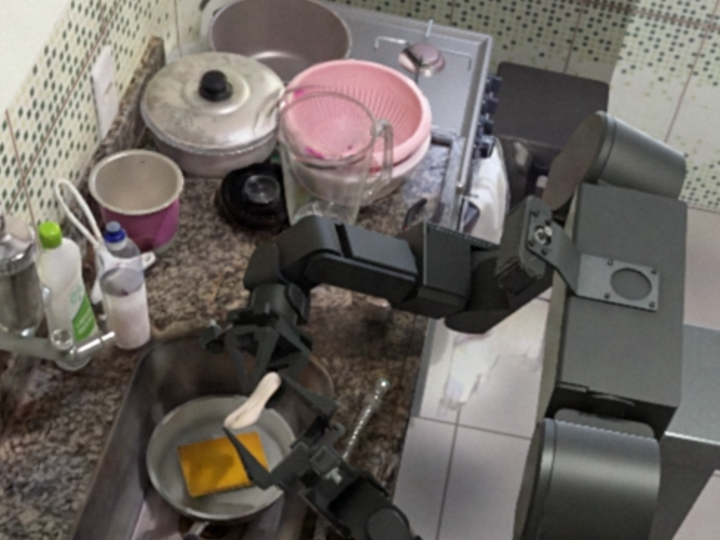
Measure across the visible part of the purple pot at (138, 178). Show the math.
Actual span: about 11.5 cm
Edges: (93, 196), (178, 204)
Span in pixels = sqrt((178 - 93)^2 + (204 - 196)^2) = 85 px
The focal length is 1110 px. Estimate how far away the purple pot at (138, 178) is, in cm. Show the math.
Depth = focal length * actual span / span in pixels = 1110 * 11.5 / 85 = 150.2 cm
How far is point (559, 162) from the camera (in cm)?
123.5
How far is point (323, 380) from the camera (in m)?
1.592
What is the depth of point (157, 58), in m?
1.760
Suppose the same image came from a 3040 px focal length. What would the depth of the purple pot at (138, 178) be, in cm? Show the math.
Depth = focal length * actual span / span in pixels = 3040 * 11.5 / 85 = 411.3 cm
